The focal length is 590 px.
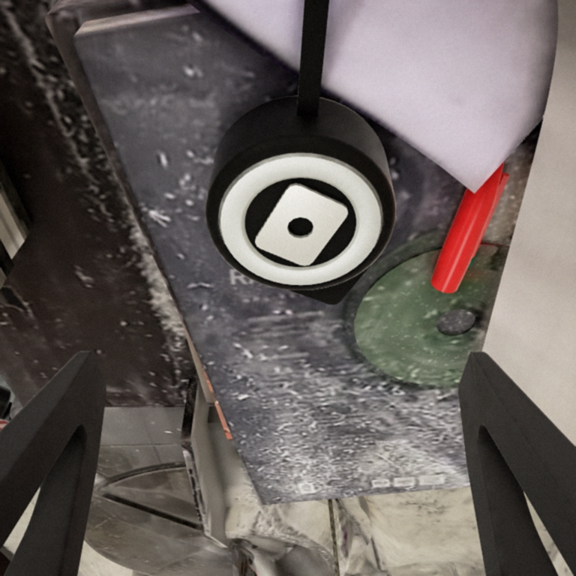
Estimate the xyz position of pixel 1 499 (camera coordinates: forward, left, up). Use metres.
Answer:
(0.087, 0.042, -0.031)

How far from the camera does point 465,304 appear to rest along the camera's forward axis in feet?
0.777

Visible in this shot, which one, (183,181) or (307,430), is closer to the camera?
(183,181)

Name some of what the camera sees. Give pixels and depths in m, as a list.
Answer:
- black tape measure (292, 220): 0.176 m
- red marker pen (476, 216): 0.197 m

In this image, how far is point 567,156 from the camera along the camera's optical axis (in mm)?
164

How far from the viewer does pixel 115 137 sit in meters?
0.189

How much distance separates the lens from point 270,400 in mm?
286

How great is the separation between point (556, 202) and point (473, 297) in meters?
0.067

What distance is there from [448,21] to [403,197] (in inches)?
2.42

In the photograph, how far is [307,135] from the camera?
159 mm

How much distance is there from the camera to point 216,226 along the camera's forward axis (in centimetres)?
17.7

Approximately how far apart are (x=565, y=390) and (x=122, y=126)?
0.563 ft

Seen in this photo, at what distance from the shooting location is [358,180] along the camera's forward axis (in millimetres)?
165

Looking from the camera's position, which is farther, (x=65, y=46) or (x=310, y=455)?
(x=310, y=455)

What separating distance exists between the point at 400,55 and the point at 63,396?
0.402ft

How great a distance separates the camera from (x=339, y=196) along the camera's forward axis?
0.170 metres

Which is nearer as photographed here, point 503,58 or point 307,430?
point 503,58

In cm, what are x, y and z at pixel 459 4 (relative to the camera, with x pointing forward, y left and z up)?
(15.6, -4.6, 7.5)
